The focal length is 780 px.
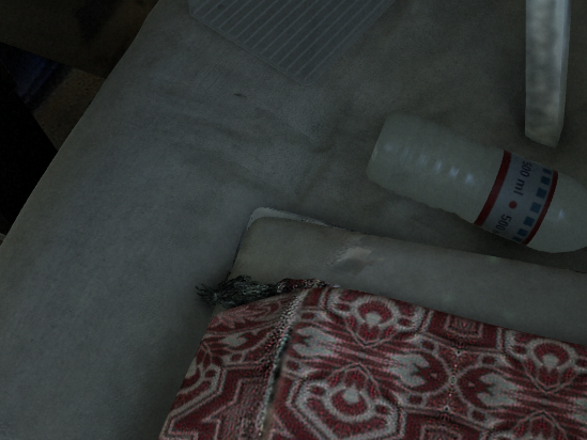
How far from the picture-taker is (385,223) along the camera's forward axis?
24.31 inches

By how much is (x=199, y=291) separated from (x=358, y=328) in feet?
0.530

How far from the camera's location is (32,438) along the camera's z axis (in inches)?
21.17

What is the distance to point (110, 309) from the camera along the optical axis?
58.1cm

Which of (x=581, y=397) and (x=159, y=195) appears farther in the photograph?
(x=159, y=195)

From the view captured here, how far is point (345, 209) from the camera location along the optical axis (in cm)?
63.4

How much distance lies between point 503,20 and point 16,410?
528 millimetres

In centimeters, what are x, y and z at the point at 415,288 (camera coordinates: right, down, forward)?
(8.1, 4.6, 51.6)

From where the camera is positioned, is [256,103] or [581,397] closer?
[581,397]

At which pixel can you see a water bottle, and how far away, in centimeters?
(551,211), 57.8 centimeters

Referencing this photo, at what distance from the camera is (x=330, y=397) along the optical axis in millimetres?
454

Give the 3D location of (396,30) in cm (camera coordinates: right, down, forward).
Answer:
(9.8, -18.1, 74.3)

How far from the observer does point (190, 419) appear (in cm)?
46.8

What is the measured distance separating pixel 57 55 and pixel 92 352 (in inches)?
37.87

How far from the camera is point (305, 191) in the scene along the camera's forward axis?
0.650 meters

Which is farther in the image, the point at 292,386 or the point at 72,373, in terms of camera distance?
the point at 72,373

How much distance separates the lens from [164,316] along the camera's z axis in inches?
22.95

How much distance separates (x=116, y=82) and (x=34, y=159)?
212 millimetres
